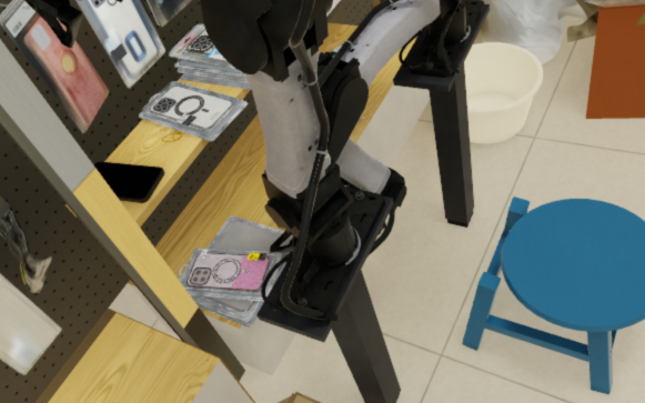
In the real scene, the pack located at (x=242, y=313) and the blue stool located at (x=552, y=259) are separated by 22 inches, point to point.
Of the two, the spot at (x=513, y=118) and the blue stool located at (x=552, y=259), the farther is the spot at (x=513, y=118).
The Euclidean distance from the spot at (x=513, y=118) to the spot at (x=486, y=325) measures 22 inches.
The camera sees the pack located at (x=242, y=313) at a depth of 43 inches.
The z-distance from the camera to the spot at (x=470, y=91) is 64 inches.
